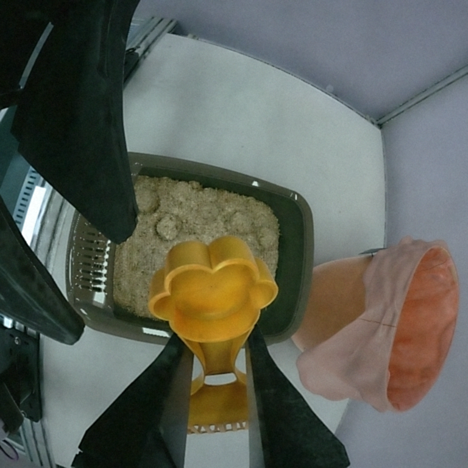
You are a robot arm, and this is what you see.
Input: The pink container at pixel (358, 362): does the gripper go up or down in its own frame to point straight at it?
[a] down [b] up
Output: a
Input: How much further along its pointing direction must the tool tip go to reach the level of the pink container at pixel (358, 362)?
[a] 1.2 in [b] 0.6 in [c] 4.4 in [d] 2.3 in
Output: d
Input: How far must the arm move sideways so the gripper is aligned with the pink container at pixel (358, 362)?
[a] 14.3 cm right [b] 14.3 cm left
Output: a
